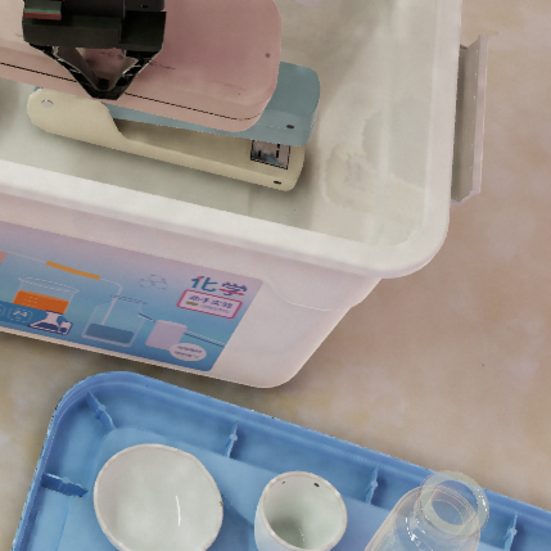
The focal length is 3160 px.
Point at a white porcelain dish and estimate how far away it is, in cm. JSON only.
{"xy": [159, 527], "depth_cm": 154.7}
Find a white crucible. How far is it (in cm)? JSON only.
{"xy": [312, 510], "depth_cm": 155.9}
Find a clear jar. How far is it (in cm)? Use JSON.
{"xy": [441, 533], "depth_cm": 150.2}
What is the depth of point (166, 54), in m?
1.49
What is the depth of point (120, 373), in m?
1.58
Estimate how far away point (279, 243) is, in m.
1.45
